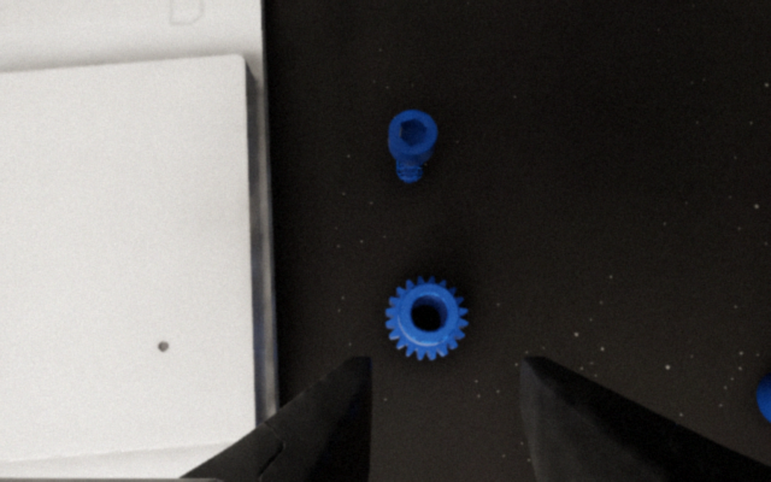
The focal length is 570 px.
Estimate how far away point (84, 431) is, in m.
0.14
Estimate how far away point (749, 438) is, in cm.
15.7
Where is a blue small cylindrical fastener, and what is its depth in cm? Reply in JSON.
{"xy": [412, 148], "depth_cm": 14.8}
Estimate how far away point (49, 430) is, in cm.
14.0
